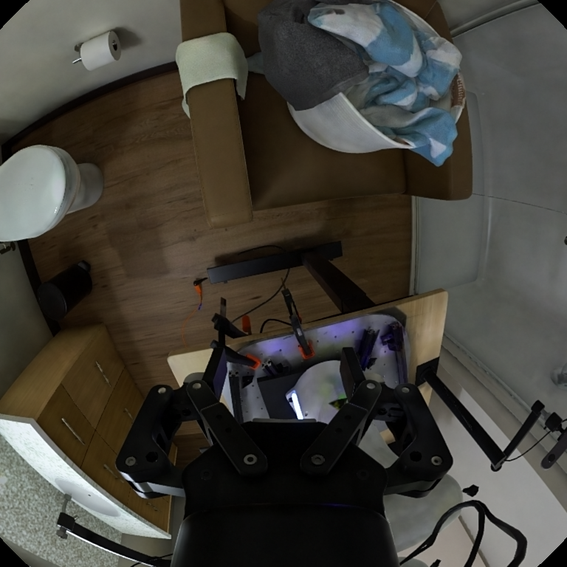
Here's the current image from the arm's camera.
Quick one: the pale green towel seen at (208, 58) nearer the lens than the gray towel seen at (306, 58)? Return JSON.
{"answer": false}
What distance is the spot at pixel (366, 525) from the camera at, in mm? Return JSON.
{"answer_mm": 47}
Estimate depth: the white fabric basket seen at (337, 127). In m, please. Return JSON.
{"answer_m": 0.503}
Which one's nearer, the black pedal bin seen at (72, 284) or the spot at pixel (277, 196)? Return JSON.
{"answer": "spot at pixel (277, 196)"}
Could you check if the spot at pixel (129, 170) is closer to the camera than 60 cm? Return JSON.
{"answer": false}
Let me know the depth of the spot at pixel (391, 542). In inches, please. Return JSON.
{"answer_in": 1.8}
